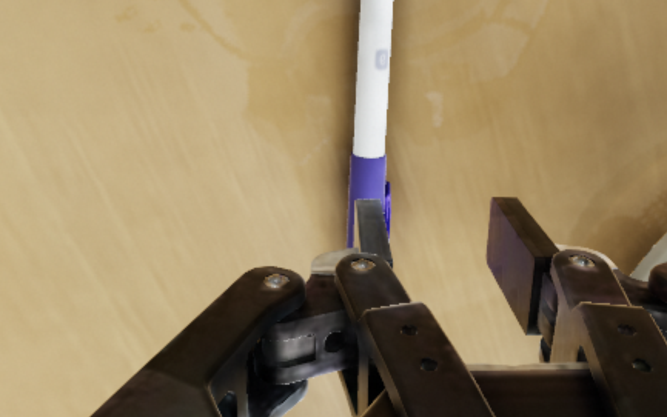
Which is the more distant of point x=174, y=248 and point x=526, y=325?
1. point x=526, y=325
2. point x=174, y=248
2
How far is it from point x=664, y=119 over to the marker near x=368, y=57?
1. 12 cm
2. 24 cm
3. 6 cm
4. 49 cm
1
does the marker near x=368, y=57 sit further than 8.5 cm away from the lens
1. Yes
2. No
1
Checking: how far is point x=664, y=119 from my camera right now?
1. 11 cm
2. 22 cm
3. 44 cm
2
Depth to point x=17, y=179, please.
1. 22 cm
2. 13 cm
1
